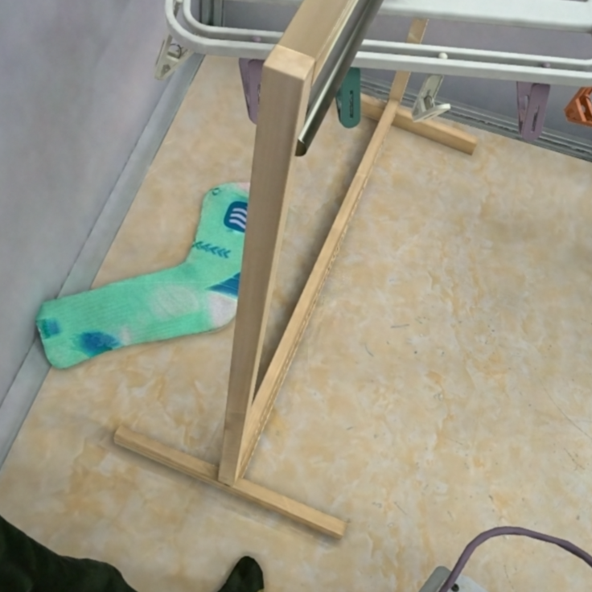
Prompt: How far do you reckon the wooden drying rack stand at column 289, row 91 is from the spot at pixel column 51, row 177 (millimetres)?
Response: about 561 millimeters

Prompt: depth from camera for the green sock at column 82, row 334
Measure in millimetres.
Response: about 878 millimeters

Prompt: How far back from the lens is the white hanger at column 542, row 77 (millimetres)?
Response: about 523 millimeters

